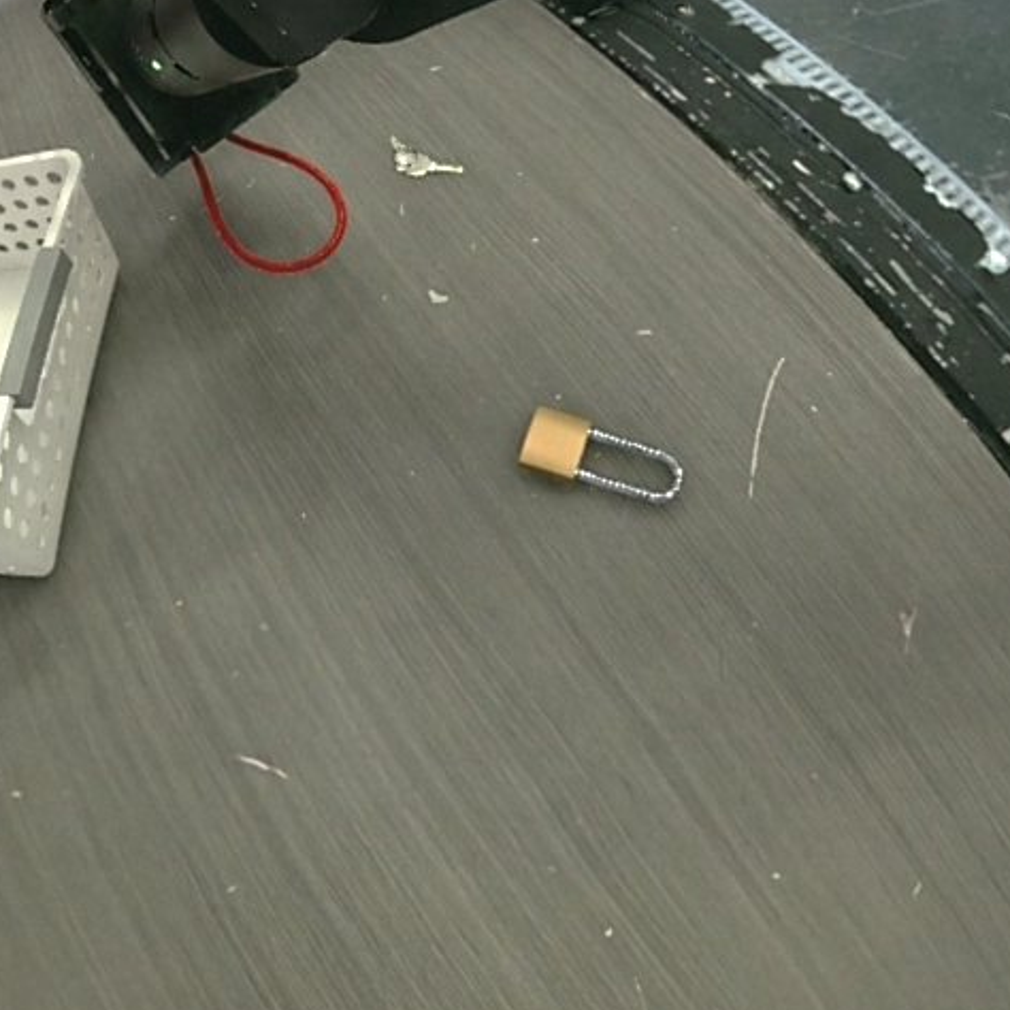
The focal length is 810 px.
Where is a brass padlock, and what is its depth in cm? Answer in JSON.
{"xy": [544, 457], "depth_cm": 35.5}
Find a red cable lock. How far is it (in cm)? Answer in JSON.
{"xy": [337, 205], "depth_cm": 37.9}
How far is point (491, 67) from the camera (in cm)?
48.8
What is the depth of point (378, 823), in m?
0.303
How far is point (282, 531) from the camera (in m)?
0.363
